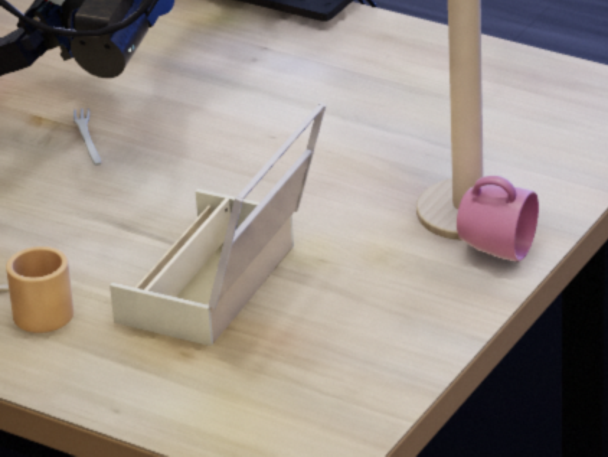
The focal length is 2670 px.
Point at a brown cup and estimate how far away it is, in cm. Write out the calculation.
Position in the image: (29, 273)
Edge pixels: (34, 246), (46, 331)
Size in the image = sqrt((46 - 34)**2 + (331 - 246)**2) = 86 px
Physical size ~ 7.9 cm
Depth = focal length * physical size / size in the image = 2670 * 7.9 / 86 = 245.3 cm
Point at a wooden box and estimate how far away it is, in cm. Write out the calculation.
Position in the image: (199, 304)
Edge pixels: (146, 330), (315, 147)
Size in the image = sqrt((315 - 146)**2 + (330 - 147)**2) = 249 px
Physical size ~ 22.7 cm
Depth = focal length * physical size / size in the image = 2670 * 22.7 / 249 = 243.4 cm
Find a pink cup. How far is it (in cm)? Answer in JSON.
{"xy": [490, 208], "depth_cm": 246.0}
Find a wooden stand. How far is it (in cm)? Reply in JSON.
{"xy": [466, 0], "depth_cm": 242.4}
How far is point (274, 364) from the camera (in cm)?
237.2
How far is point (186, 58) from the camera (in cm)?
283.7
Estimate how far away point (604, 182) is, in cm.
260.2
